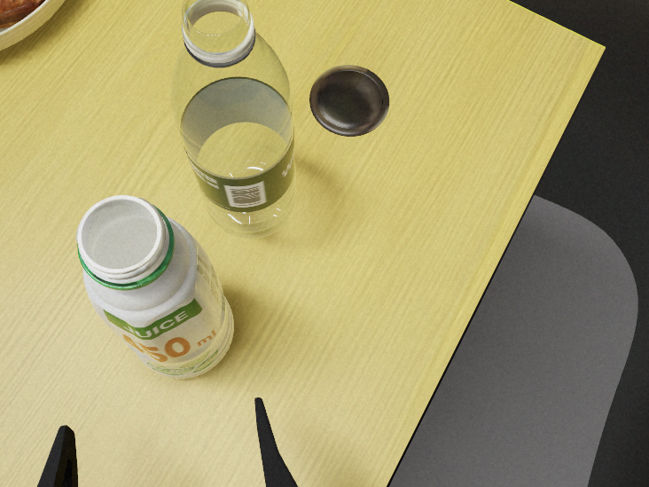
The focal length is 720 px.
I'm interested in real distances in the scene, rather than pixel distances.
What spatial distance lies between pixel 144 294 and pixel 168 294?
0.01 meters

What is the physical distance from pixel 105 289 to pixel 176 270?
3.2 centimetres

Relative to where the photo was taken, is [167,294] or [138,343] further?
[138,343]

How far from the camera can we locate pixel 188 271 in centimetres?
33.6

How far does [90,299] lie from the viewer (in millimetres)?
339

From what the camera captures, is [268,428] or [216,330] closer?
[268,428]

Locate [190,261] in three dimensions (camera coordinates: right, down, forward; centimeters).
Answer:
(-6.3, 0.8, 33.8)

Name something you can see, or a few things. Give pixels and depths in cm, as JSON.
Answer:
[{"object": "clear water bottle", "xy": [222, 79], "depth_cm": 32.2}, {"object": "white juice bottle", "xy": [130, 264], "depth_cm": 41.0}, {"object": "round plate", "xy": [10, 36], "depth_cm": 52.3}]

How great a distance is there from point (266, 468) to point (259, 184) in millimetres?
163

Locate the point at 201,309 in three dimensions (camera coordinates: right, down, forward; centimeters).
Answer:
(-6.2, 3.3, 36.1)

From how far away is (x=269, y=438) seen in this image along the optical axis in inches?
12.84

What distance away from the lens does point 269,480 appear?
0.31 m

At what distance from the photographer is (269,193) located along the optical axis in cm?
43.0

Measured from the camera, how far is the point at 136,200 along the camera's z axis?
11.94 inches

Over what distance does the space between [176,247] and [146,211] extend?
2.5cm

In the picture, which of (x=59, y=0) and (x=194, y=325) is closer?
(x=194, y=325)

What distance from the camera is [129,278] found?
29.9 cm

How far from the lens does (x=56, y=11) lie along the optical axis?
1.795ft
